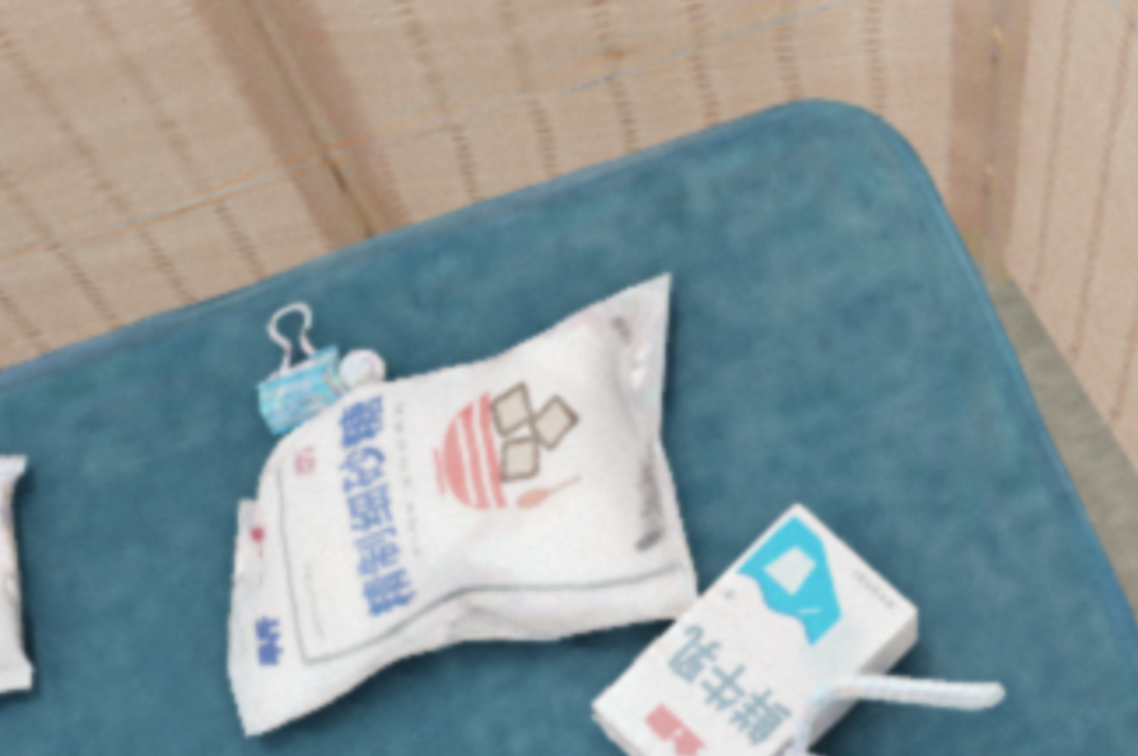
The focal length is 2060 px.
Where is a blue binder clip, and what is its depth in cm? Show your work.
Location: (295, 404)
Opposite edges: (266, 379), (336, 344)
Size in pixels = √((336 − 266)² + (379 − 344)²) = 78 px
Actual size ≈ 3.2 cm
Depth = focal length × actual size ÷ size in pixels = 2060 × 3.2 ÷ 78 = 84.5 cm
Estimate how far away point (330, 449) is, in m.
0.806
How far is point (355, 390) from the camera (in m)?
0.823
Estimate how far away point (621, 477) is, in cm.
81.0
